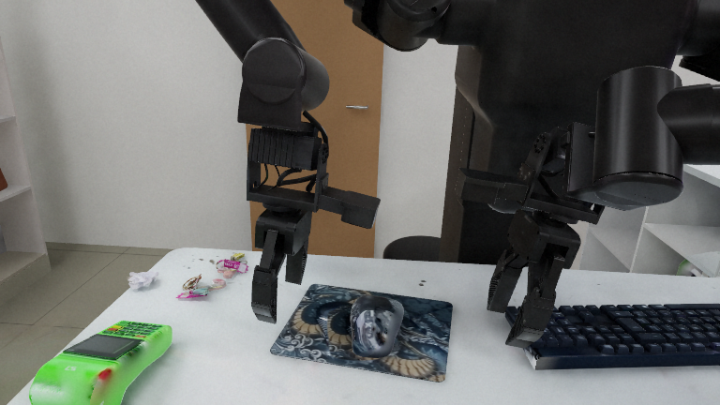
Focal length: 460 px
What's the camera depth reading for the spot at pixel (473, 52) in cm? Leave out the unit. 66.2
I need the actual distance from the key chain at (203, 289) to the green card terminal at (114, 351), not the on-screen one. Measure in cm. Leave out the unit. 20.3
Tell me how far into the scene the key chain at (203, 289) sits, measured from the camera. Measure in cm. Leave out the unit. 72.0
